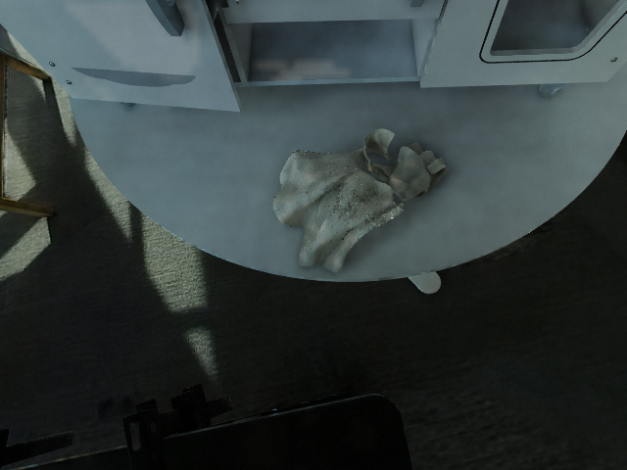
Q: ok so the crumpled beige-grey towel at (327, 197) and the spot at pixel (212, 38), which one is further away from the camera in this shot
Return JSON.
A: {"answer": "crumpled beige-grey towel at (327, 197)"}
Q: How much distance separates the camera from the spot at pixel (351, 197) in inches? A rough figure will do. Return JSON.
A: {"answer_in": 17}
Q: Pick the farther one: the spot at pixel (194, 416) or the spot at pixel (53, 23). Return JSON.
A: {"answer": "spot at pixel (53, 23)"}
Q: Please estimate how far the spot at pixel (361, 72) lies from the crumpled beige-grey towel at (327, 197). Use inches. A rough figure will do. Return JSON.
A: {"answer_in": 8}
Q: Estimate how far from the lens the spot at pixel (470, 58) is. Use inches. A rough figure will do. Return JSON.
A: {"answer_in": 18}
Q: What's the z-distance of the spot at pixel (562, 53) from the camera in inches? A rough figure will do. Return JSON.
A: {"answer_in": 18}
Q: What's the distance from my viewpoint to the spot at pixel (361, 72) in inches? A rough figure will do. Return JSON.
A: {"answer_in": 20}
